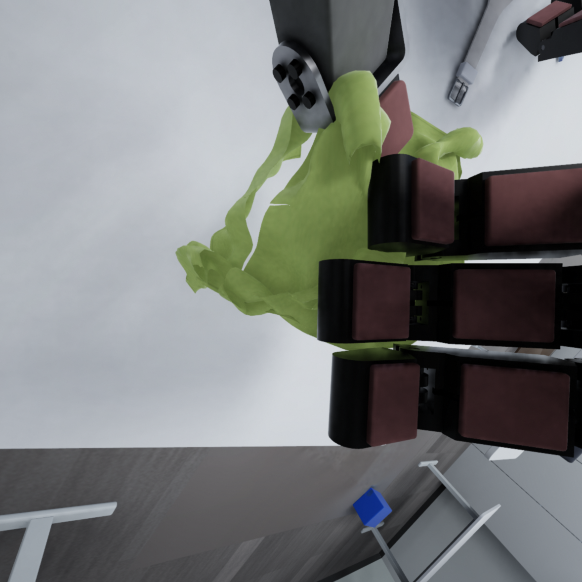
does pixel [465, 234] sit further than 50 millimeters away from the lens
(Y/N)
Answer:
Y
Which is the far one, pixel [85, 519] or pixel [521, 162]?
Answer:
pixel [85, 519]
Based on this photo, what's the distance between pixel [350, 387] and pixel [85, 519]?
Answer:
~1966 millimeters
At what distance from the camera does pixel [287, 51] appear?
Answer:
~70 millimeters
